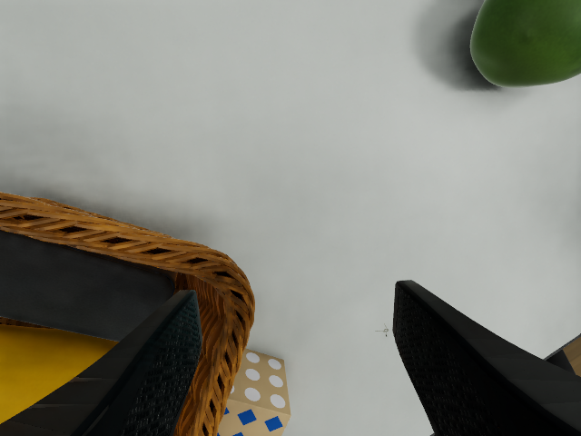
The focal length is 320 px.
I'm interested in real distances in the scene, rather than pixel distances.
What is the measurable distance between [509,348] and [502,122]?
21.8 centimetres

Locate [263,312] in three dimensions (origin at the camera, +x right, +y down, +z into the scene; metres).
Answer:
(-0.021, 0.074, 0.250)

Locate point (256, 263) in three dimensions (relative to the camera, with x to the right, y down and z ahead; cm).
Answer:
(-2.5, 3.4, 23.9)

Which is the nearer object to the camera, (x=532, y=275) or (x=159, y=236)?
(x=159, y=236)

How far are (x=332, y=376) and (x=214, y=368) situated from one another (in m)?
0.156

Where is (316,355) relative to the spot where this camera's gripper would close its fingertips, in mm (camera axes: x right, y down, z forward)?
(20, 81, 152)

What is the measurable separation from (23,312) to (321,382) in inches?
8.65

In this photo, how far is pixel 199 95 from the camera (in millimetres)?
205

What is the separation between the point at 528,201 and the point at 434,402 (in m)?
0.232

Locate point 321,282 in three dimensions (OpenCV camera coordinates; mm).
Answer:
(24, 51, 250)

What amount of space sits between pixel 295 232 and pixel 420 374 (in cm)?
15.0

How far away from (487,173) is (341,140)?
0.117 m

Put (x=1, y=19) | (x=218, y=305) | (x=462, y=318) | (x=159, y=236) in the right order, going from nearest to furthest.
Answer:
(x=462, y=318)
(x=159, y=236)
(x=218, y=305)
(x=1, y=19)

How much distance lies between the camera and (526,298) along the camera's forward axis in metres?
0.278

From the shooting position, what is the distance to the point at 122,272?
18.2 cm

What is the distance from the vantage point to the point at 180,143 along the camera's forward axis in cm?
21.1

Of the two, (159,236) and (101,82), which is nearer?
(159,236)

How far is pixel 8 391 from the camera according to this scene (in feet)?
0.546

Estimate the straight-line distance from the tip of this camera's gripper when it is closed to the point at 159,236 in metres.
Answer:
0.066

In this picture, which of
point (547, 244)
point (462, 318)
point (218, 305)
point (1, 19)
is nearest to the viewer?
point (462, 318)

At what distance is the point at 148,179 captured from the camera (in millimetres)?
214

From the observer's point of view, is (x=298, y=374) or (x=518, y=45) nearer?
(x=518, y=45)

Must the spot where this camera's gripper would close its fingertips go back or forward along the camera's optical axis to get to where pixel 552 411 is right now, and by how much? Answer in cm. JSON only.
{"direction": "back", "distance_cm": 6.2}

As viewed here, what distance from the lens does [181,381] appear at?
0.319ft

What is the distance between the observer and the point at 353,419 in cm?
28.8

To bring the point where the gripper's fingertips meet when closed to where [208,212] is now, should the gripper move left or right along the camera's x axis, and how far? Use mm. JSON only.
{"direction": "left", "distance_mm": 60}

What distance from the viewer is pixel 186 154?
213 mm
